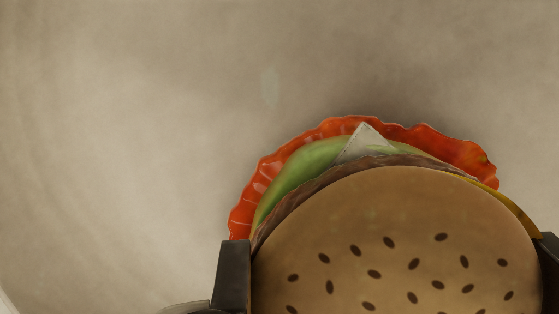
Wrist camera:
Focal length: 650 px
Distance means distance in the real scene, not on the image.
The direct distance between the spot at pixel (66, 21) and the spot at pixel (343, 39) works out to 8.5 cm.
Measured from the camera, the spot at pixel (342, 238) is 13.5 cm away.
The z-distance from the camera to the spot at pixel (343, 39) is 20.1 cm.
